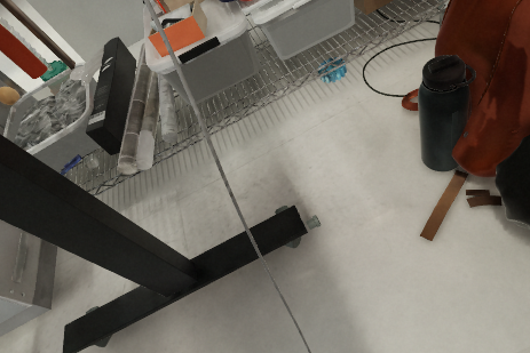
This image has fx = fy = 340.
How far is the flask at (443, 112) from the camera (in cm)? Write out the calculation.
Physical span ≈ 9.5 cm
Edge pixels: (418, 107), (468, 117)
Span in pixels = √((468 − 418)² + (117 − 107)²) = 51 px
Depth = focal length × physical span ÷ span in pixels = 340 × 9.5 ÷ 51 = 63.3 cm
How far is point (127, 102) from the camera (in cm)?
113.5
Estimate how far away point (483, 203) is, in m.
0.716
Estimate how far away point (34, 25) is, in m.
0.440
